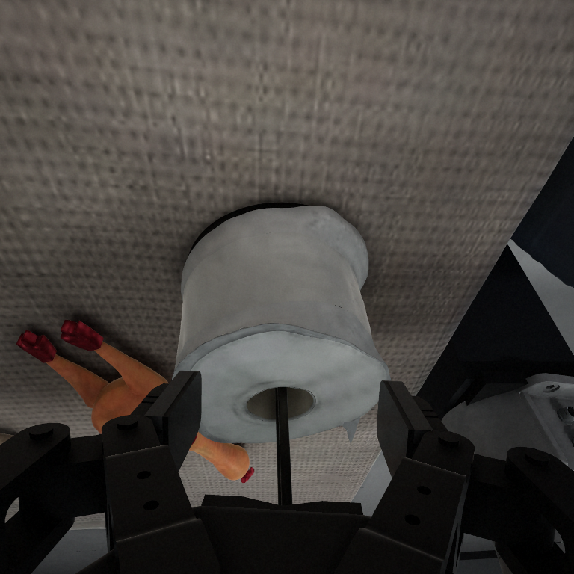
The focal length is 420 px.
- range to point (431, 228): 29 centimeters
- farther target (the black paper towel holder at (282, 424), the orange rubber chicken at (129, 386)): the orange rubber chicken
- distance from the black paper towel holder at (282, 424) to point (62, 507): 13 centimeters
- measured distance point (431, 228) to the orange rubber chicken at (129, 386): 28 centimeters
